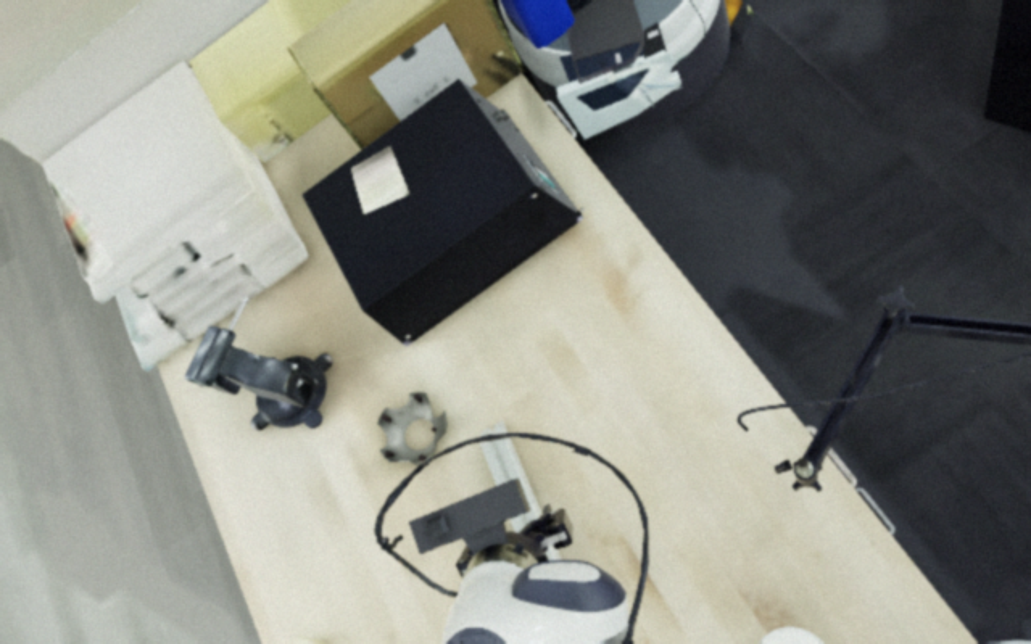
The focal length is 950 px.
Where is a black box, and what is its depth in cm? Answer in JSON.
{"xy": [485, 197], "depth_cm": 137.9}
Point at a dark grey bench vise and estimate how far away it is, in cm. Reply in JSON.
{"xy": [300, 377], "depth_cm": 146.2}
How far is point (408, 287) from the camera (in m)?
1.388
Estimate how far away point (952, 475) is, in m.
1.978
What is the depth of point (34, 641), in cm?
258.4
